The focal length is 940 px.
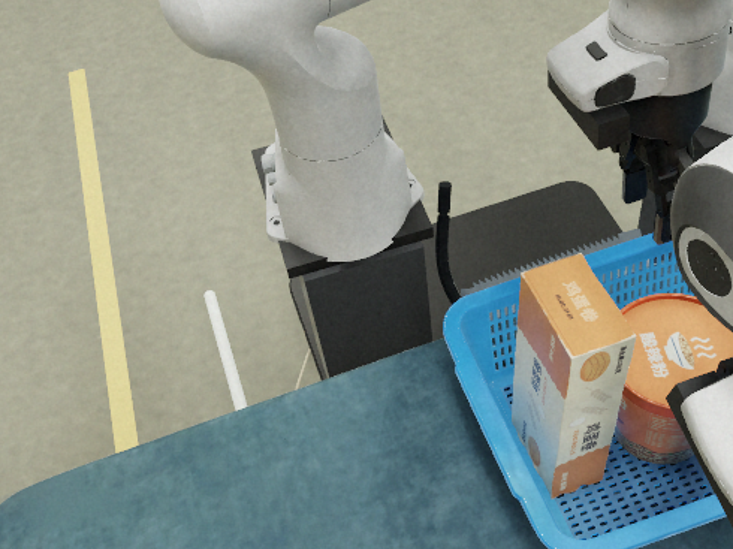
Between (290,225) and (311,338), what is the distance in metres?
0.66

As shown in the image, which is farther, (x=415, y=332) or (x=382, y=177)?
(x=415, y=332)

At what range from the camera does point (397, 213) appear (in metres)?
1.04

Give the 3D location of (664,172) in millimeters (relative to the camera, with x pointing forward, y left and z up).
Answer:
(774, -246, 84)

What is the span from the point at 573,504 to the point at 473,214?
103.1cm

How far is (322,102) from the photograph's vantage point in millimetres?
879

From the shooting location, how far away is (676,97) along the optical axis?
0.71 m

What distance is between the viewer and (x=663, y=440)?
80.9cm

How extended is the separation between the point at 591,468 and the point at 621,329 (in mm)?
196

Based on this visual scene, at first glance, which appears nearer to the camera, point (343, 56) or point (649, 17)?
point (649, 17)

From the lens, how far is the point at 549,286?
27.96 inches

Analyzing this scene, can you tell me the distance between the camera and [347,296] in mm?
1084

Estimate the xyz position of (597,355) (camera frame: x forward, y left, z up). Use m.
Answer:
(0.677, -0.167, -0.058)

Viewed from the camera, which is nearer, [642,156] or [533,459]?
[642,156]

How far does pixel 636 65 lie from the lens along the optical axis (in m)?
0.68

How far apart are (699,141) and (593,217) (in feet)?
2.28

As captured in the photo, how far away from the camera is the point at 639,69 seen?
2.236 feet
